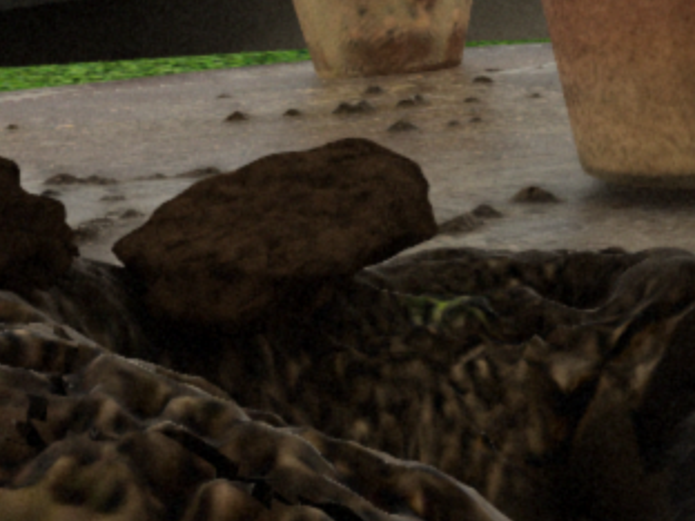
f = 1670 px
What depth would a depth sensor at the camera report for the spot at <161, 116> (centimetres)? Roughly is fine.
I'd say 62 centimetres.
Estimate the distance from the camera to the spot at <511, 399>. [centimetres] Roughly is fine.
I'd say 19 centimetres.
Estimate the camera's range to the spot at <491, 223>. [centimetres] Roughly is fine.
The spot at <491, 223> sits about 38 centimetres away.
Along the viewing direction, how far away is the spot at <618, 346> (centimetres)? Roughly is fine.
It's roughly 20 centimetres from the lens.
